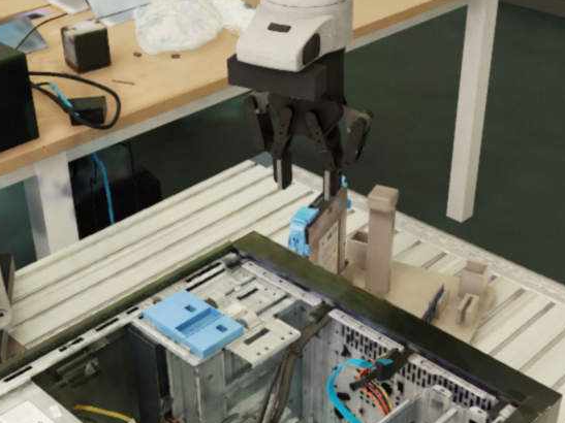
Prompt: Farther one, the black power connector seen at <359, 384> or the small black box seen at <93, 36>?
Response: The small black box

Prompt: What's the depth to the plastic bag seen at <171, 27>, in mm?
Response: Approx. 1916 millimeters

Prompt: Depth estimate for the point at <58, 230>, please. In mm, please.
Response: Approx. 1718 millimeters

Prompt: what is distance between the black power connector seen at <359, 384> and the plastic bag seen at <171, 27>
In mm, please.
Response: Approx. 1275 millimeters

